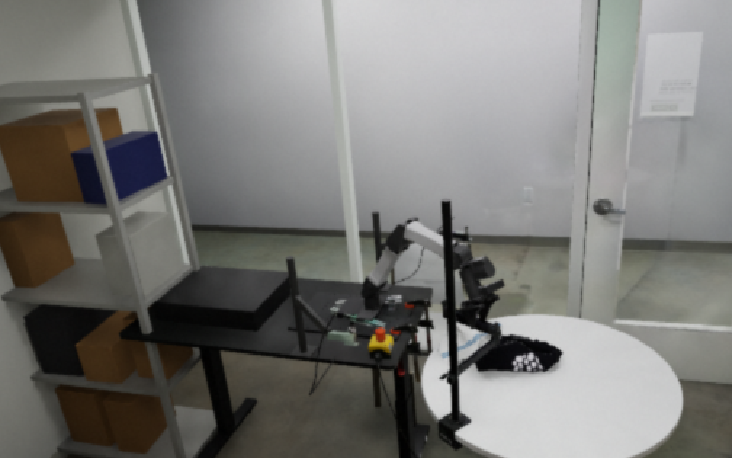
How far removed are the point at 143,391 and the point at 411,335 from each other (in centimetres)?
123.4

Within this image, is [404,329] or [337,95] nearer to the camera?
[404,329]

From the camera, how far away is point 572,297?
320.4cm

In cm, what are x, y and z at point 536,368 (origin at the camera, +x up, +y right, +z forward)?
(-50.6, 61.9, 219.1)

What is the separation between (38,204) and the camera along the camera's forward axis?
2.454 meters

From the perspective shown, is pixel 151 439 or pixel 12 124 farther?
pixel 151 439

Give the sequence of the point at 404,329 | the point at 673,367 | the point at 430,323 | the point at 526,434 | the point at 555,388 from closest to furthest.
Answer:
the point at 526,434, the point at 555,388, the point at 404,329, the point at 430,323, the point at 673,367

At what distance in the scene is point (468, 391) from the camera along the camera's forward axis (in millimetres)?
2142

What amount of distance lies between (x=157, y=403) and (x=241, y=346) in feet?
3.043

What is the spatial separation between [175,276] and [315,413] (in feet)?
3.527

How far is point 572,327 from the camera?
8.088ft

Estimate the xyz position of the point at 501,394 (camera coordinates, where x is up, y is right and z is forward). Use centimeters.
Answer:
(-57.8, 47.4, 210.9)

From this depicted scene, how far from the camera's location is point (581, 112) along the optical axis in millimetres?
2852

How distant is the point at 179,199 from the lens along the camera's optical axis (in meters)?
2.692

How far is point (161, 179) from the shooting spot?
8.583 feet

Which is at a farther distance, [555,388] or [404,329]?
[404,329]

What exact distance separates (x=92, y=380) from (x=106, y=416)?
28.3 centimetres

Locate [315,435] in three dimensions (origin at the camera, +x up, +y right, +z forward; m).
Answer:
(-1.034, -0.250, 3.048)

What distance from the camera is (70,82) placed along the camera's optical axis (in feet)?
8.391

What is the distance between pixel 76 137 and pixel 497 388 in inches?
72.08

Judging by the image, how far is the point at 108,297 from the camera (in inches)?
101.65

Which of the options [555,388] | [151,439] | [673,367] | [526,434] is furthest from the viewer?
[673,367]

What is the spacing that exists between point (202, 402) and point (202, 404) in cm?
2.7
